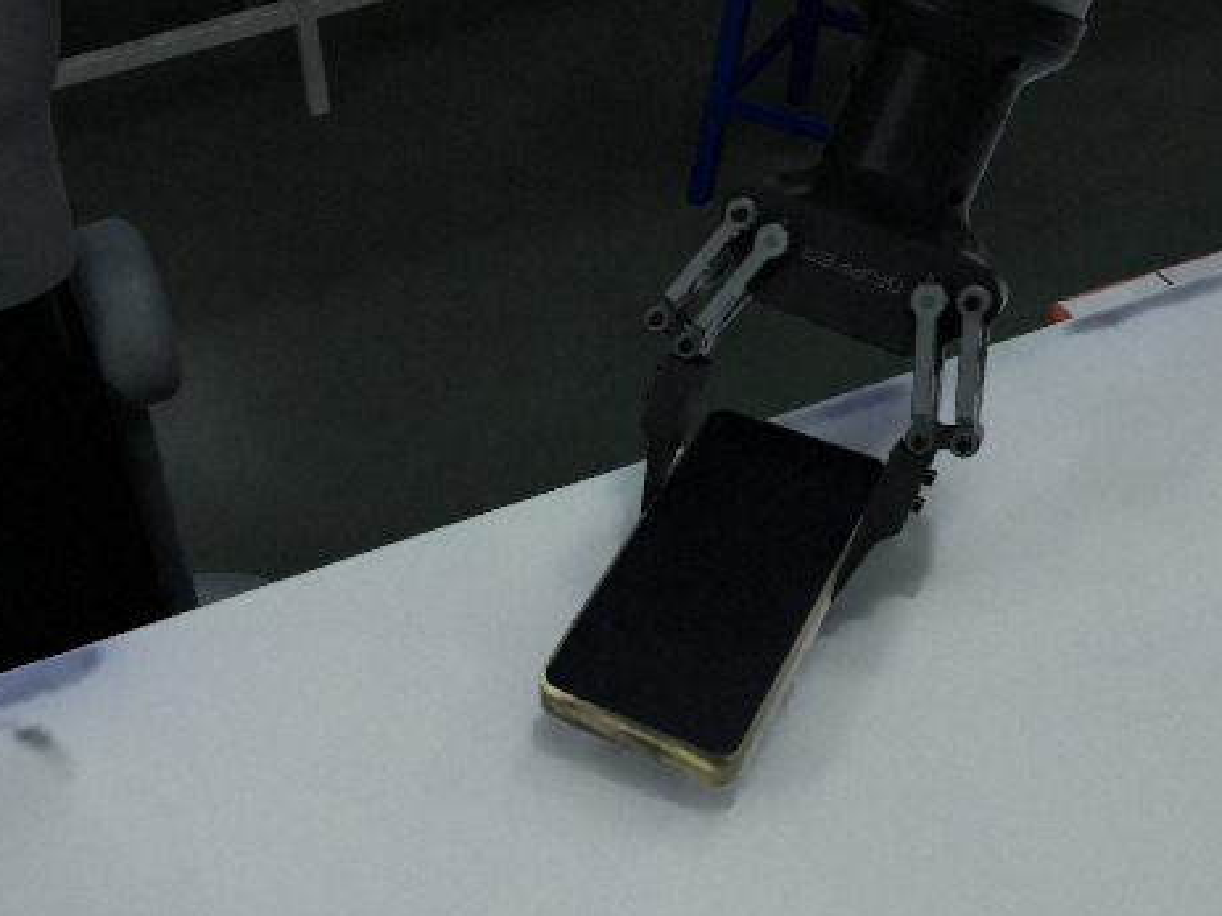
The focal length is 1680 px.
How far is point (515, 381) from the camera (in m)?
2.538
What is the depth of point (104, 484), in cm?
130.9
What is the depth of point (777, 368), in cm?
250.2
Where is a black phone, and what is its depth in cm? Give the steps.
Location: (708, 632)
Edges: (625, 541), (812, 639)
Size in the image = sqrt((812 - 625)^2 + (639 - 541)^2) = 211 px
Real size: about 7.1 cm
Distance from the camera = focal length * real size / size in the image = 1680 * 7.1 / 211 = 56.5 cm
